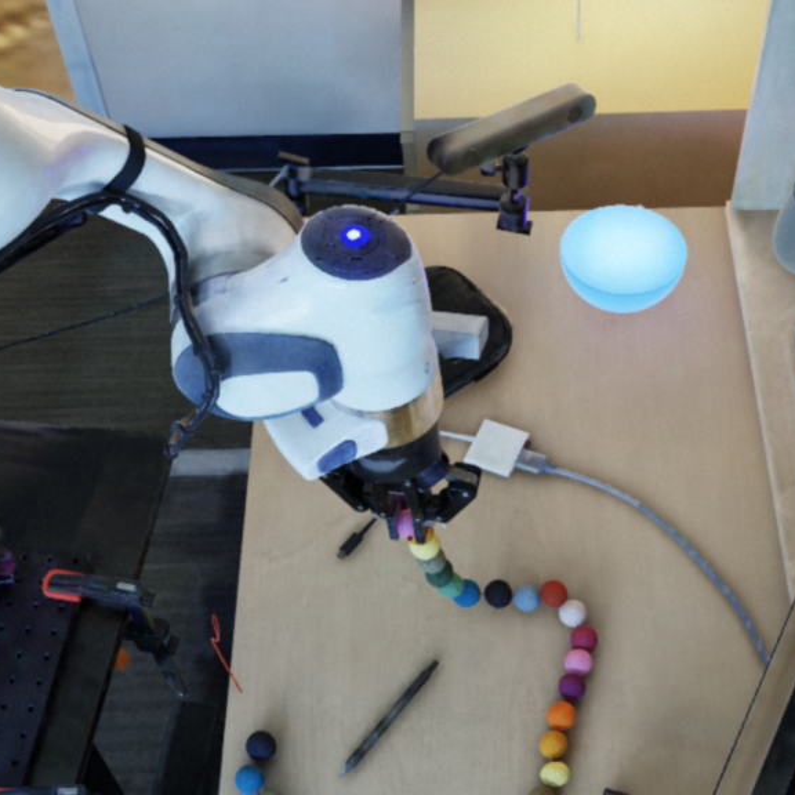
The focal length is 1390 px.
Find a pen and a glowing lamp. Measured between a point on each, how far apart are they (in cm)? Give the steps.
Pen: at (389, 715), depth ≈ 130.7 cm
Glowing lamp: at (639, 256), depth ≈ 155.8 cm
Gap in the image plane ≈ 52.8 cm
Depth gap = 155.8 - 130.7 = 25.1 cm
Straight-line distance = √(gap in the image plane² + depth gap²) = √(52.8² + 25.1²) = 58.5 cm
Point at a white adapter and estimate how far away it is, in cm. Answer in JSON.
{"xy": [497, 450], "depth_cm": 148.6}
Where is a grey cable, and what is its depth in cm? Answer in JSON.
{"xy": [536, 461], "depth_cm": 147.4}
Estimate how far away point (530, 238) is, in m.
1.683
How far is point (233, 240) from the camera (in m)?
0.948
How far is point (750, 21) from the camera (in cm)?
197.1
